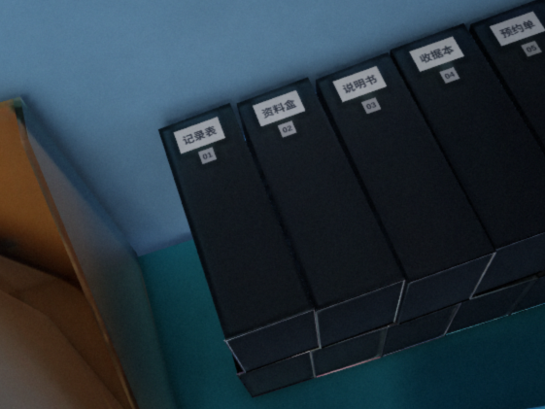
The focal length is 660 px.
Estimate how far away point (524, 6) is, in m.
0.50
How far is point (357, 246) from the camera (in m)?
0.44
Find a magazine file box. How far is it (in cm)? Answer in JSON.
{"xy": [101, 291], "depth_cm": 47.7}
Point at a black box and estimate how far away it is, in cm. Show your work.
Pixel: (354, 347)
Edge pixels: (312, 364), (385, 341)
Span in pixels = √((385 - 312)² + (364 - 341)²) = 77 px
Actual span ≈ 6.5 cm
Distance = focal length · actual span / span in pixels = 660 · 6.5 / 77 = 55.7 cm
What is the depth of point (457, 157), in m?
0.46
